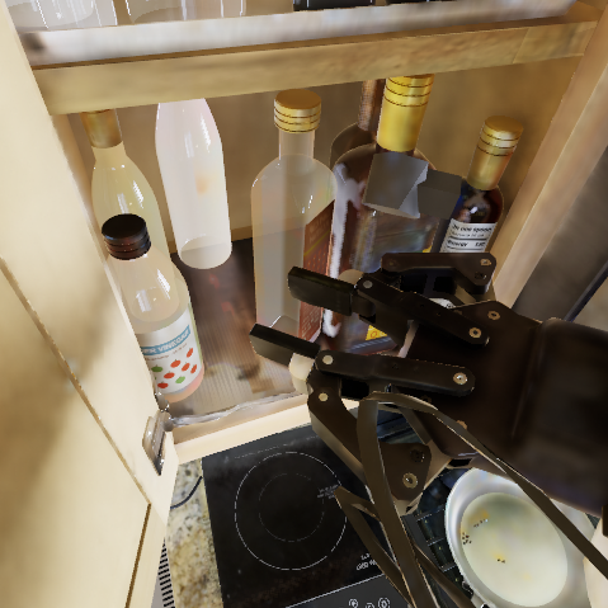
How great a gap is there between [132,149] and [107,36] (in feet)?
1.05

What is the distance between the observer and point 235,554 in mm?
737

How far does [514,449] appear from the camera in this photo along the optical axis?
17.1cm

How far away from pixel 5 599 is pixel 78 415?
2.84 inches

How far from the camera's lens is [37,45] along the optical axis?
175 mm

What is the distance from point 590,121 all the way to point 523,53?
0.226ft

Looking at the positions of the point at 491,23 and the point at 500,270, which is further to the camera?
the point at 500,270

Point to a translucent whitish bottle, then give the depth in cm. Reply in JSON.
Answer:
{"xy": [197, 207], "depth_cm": 47.7}

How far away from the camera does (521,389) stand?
18.5 centimetres

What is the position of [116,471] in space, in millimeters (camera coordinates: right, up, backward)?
(-108, -97, -251)

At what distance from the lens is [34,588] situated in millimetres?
170

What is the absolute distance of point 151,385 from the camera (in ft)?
1.07

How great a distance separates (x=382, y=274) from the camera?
238 millimetres

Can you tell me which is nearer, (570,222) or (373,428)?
(373,428)

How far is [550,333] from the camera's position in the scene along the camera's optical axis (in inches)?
7.00

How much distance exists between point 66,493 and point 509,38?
32.6cm

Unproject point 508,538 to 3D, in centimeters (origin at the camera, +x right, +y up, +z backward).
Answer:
(37.3, -42.9, -80.5)

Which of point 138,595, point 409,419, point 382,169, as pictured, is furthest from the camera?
point 138,595
